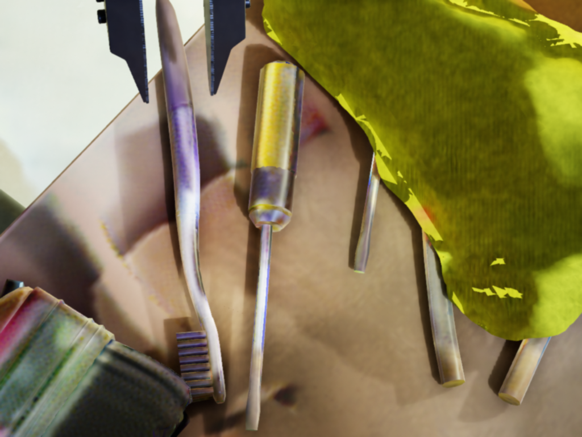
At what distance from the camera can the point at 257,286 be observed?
0.58m

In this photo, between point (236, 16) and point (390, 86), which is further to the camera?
point (390, 86)

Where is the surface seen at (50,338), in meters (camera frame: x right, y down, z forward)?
(-0.090, 0.045, 0.554)

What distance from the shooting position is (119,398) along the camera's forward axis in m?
0.55

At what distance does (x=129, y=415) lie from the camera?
542mm

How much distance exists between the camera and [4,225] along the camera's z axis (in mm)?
1161

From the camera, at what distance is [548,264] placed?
56.6cm

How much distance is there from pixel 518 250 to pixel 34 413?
193 millimetres

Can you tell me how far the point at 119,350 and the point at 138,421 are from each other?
1.16 inches

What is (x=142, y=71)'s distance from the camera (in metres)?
0.56

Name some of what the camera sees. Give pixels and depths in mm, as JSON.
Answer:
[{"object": "thin rod", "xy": [362, 242], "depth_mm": 597}, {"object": "yellow screwdriver", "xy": [281, 86], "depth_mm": 610}]

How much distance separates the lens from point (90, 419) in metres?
0.54

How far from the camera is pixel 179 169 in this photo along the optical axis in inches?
23.61

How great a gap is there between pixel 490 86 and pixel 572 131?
3.8cm

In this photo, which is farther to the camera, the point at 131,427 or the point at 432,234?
the point at 432,234

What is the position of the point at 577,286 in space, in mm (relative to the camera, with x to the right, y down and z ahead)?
(111, 26, 570)

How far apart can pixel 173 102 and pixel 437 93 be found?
0.361 ft
